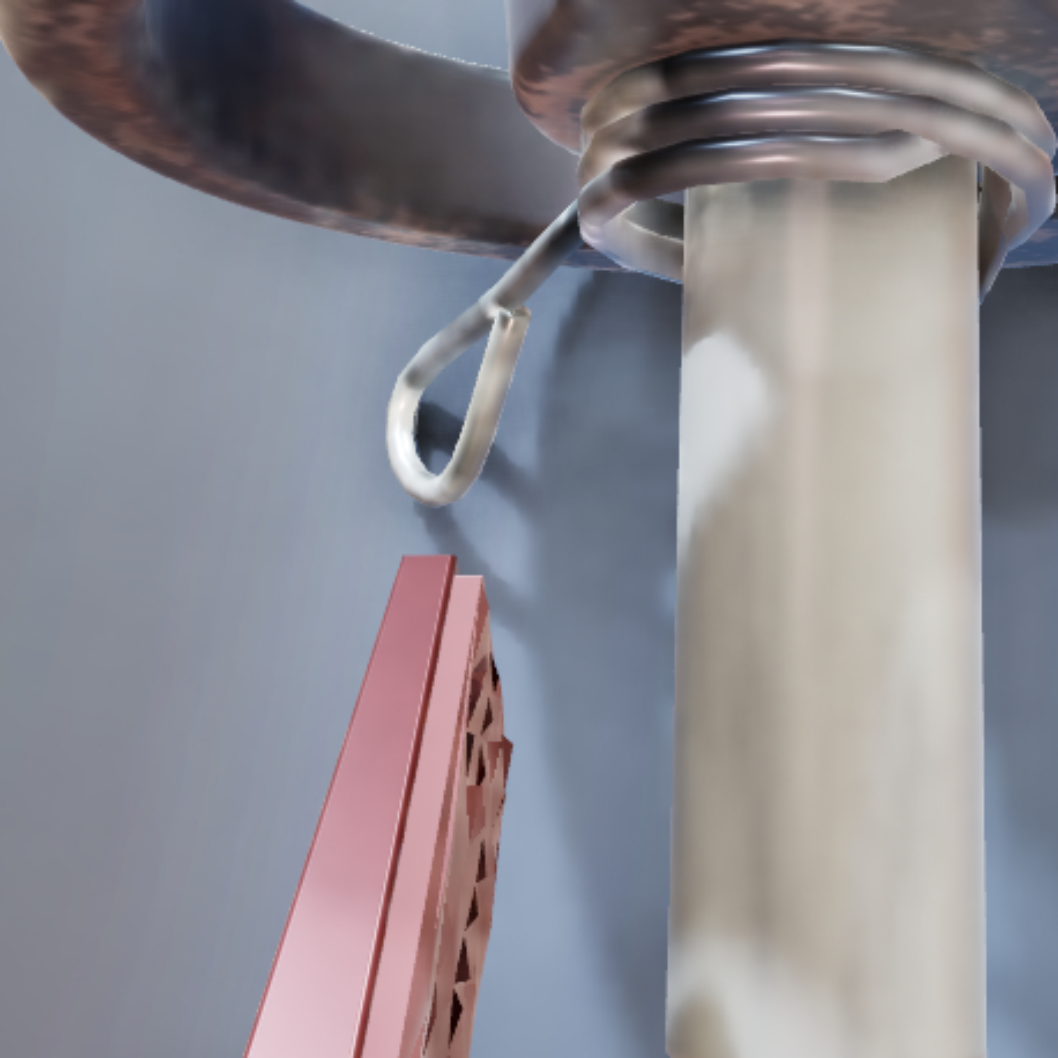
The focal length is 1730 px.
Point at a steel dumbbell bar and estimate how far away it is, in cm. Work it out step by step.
Pixel: (855, 490)
Endpoints: (675, 620), (981, 620)
Size in the image = 981 - 675 = 306 px
True size ≈ 2.6 cm
Distance = focal length · true size / size in the image = 1730 · 2.6 / 306 = 14.7 cm
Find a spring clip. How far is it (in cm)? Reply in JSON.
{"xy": [888, 112], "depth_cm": 13.8}
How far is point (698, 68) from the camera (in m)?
0.14
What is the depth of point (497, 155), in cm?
20.9
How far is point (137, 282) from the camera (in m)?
0.23
